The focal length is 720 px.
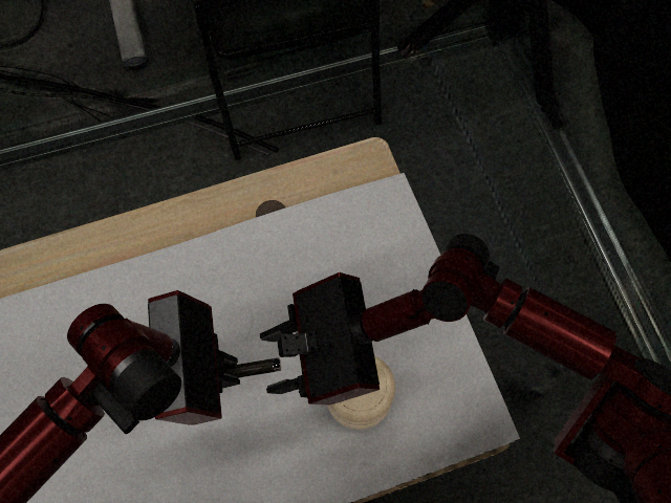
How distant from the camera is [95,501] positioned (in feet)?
3.55

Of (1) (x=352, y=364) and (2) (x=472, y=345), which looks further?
(2) (x=472, y=345)

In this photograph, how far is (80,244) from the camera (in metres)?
1.27

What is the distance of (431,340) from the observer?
117.3cm

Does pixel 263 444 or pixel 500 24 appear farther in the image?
pixel 500 24

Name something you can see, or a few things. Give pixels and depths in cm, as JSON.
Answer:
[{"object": "folding chair", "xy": [327, 20], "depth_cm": 168.4}]

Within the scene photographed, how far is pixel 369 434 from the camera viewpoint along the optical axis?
111.7cm

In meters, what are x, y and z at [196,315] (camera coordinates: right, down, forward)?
(-0.175, 0.081, 0.910)

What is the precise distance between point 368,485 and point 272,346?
0.26 metres

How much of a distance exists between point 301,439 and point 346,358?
289 millimetres

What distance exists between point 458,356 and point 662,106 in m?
0.90

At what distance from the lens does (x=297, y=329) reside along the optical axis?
985 mm

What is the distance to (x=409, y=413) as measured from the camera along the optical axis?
112.8 cm

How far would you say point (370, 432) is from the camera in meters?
1.12

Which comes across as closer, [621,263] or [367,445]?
[367,445]

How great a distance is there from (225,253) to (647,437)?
0.72 meters

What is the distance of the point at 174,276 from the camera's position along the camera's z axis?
1220 mm

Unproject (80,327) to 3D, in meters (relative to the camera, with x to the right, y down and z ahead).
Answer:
(-0.254, 0.076, 0.720)
